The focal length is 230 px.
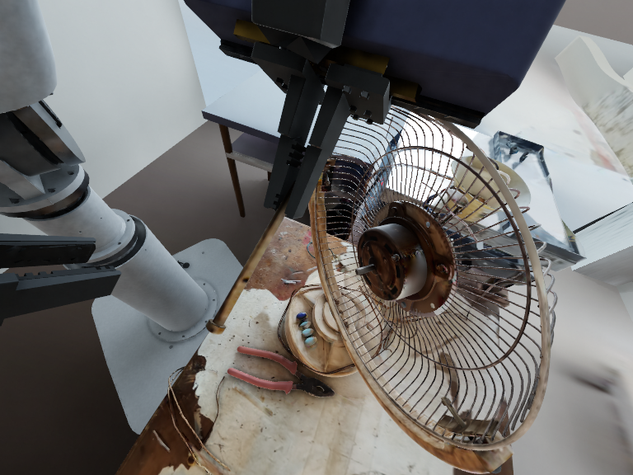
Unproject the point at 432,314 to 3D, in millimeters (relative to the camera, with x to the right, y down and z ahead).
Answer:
(137, 91, 266)

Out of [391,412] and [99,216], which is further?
[99,216]

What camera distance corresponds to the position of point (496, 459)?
0.589ft

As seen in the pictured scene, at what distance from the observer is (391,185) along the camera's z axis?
502 millimetres

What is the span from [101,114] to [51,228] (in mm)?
1472

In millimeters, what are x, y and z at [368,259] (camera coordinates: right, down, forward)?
(68, 28, 291)

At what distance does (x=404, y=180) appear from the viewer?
1.700ft

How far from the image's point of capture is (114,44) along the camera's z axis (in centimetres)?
128.3

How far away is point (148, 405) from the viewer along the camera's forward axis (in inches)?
28.87

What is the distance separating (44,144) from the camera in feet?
1.012

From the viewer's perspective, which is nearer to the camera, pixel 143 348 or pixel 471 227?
pixel 471 227

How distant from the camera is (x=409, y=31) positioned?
7.9 centimetres

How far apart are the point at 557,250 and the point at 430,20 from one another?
1.869 ft

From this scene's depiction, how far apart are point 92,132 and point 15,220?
0.609 metres

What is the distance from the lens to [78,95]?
1.219 meters

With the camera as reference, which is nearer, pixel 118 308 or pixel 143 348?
pixel 143 348

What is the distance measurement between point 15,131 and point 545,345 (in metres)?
0.550

